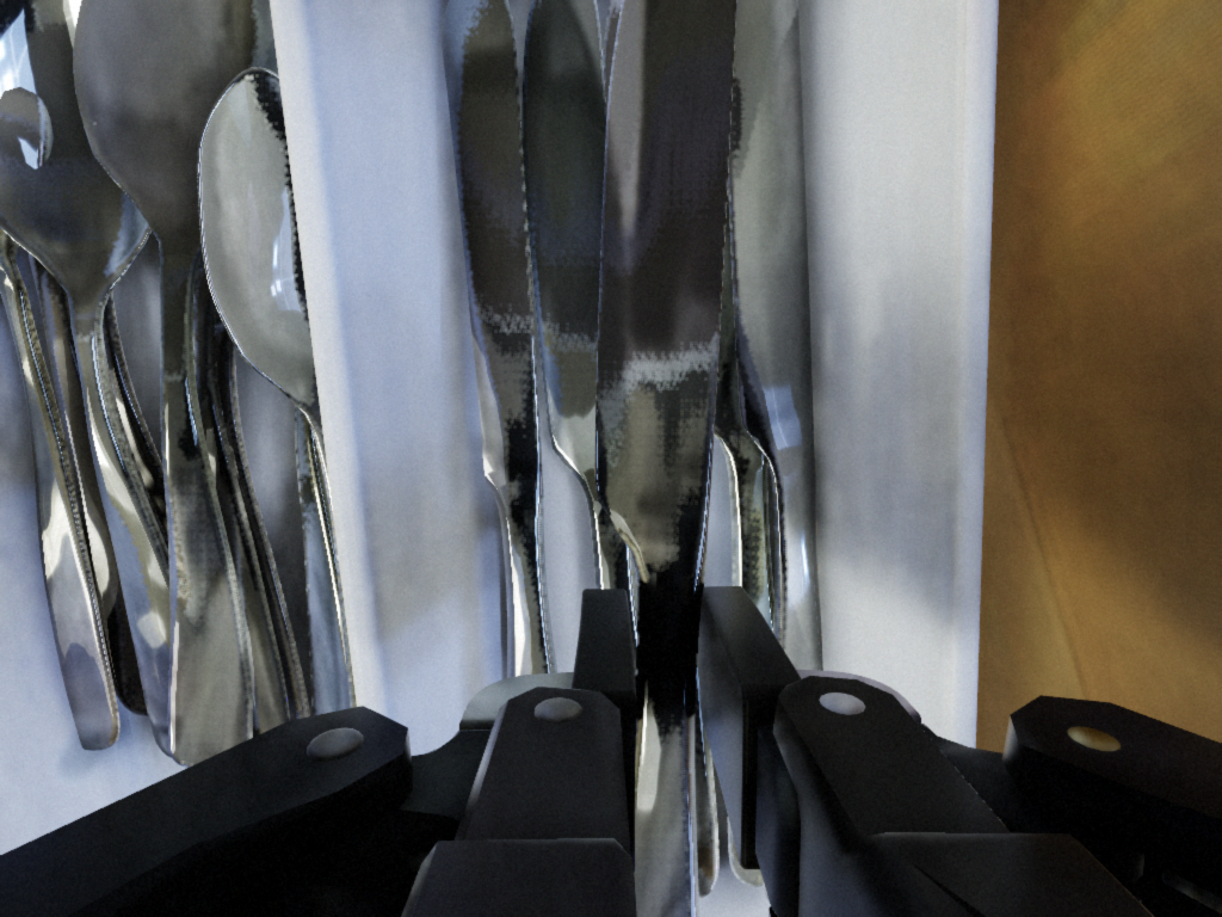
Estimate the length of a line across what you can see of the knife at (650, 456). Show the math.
True size ≈ 1.9 cm
Endpoints: (594, 454), (712, 459)
Apparent size = sqrt((712 - 594)^2 + (459 - 454)^2) = 118 px
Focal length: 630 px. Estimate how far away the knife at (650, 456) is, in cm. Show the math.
Distance = focal length * true size / apparent size = 630 * 1.9 / 118 = 10.1 cm
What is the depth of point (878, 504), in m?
0.12
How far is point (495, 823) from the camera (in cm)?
4.3
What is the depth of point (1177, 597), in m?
0.10
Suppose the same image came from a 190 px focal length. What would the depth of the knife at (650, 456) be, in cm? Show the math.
Distance = focal length * true size / apparent size = 190 * 1.9 / 118 = 3.1 cm
